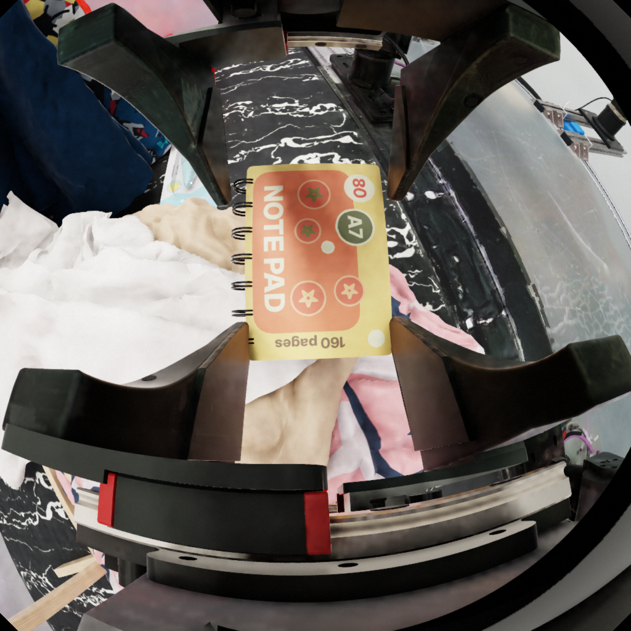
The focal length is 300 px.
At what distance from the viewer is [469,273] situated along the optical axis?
310 mm

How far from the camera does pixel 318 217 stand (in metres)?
0.152

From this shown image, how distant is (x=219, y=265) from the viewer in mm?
240

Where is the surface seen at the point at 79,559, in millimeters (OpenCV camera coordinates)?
(-280, 289, 188)

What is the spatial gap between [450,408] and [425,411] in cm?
2.4

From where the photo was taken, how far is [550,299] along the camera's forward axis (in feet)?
1.004

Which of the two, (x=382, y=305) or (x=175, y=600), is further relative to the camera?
(x=382, y=305)

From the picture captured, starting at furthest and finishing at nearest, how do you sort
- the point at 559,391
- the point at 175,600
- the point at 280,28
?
the point at 280,28
the point at 559,391
the point at 175,600

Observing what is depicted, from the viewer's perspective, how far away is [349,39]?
0.100 m

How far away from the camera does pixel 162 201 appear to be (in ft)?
1.012

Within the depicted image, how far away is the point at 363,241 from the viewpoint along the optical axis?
0.152m

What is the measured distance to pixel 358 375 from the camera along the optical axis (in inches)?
10.10

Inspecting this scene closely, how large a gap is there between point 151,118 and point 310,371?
0.582ft

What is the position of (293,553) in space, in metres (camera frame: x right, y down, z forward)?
(-0.002, 0.026, 0.026)

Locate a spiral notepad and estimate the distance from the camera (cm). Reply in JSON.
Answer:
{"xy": [334, 294], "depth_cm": 15.1}

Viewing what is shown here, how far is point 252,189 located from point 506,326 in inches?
11.94

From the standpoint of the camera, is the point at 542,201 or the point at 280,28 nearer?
the point at 280,28

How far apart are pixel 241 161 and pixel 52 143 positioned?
0.739 ft
